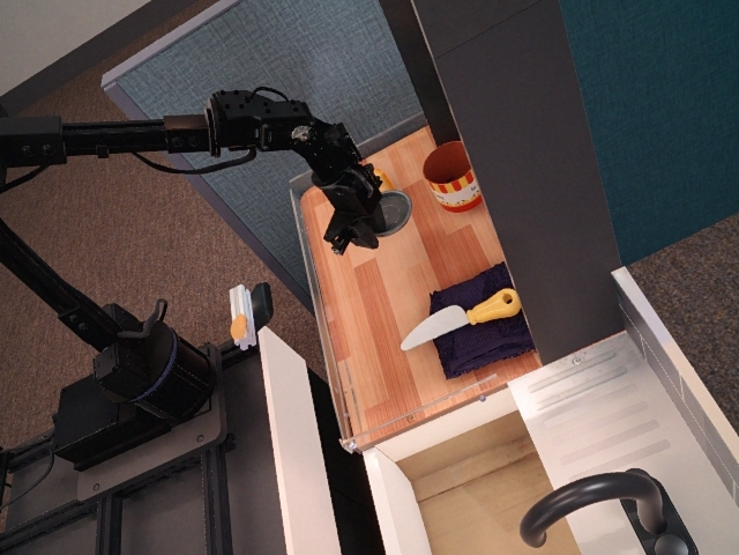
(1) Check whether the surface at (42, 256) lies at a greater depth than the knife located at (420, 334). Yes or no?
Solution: Yes.
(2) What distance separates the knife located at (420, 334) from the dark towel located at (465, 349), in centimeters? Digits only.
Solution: 5.1
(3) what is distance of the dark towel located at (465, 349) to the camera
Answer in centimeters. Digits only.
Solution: 62.1
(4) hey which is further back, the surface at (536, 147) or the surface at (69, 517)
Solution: surface at (69, 517)
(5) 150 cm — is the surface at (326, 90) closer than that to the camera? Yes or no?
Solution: Yes.
